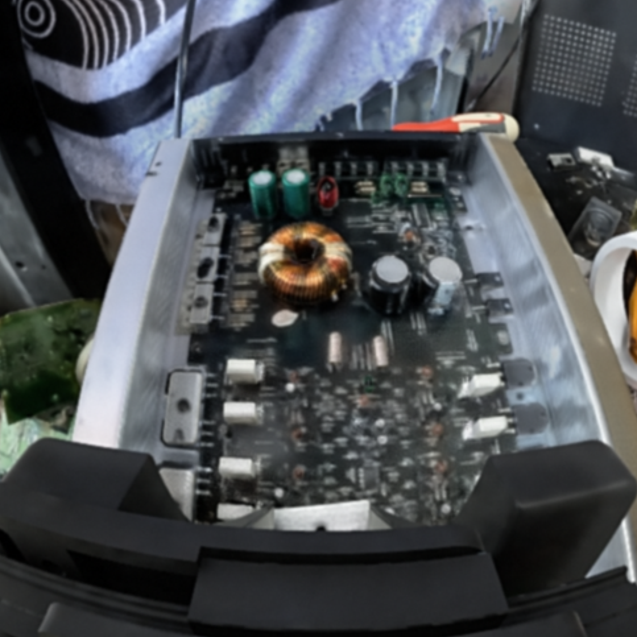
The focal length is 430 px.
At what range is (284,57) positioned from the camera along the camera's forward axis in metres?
0.323

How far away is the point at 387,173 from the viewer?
0.927 ft

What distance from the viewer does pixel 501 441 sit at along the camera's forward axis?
19.0 centimetres

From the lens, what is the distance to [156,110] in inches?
13.69

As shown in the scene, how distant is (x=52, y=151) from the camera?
0.415 metres

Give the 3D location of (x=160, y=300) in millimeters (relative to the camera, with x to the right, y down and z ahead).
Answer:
(-85, -9, 220)

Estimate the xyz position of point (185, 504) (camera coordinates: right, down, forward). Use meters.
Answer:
(-0.058, 0.083, 0.171)

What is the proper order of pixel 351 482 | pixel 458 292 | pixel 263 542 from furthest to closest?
pixel 458 292 > pixel 351 482 > pixel 263 542

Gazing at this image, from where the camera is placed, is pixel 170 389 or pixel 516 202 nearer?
pixel 170 389

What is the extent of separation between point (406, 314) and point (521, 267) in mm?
75

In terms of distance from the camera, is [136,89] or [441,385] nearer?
[441,385]

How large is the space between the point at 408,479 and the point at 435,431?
2.5 cm

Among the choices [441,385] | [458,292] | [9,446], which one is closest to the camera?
[441,385]

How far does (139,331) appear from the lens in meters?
0.185

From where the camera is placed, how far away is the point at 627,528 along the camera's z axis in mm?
129

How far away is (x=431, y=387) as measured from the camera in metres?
0.207

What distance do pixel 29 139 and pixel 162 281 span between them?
325 millimetres

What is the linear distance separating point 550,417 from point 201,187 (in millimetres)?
271

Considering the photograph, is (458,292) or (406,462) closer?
(406,462)

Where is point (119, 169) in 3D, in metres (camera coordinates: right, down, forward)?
(-0.227, -0.164, 0.426)

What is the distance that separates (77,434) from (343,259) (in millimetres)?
156

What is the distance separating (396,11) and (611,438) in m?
0.354

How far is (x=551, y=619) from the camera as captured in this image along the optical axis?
0.091 feet
